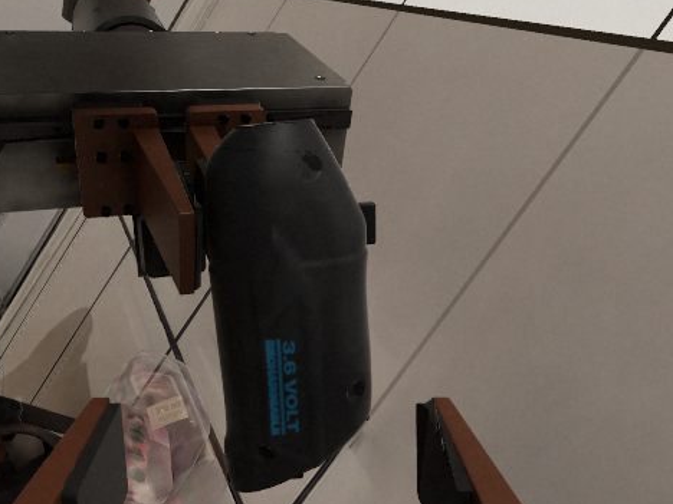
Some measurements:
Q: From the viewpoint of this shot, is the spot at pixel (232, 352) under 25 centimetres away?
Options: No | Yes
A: Yes
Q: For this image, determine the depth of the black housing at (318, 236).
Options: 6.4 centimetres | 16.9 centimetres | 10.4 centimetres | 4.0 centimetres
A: 16.9 centimetres
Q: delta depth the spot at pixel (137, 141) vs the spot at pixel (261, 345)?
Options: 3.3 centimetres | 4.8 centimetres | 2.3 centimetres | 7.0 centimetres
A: 3.3 centimetres
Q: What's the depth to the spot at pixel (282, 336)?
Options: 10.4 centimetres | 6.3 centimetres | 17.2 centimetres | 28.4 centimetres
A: 17.2 centimetres
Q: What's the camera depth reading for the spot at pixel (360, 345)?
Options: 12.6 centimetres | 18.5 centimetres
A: 18.5 centimetres
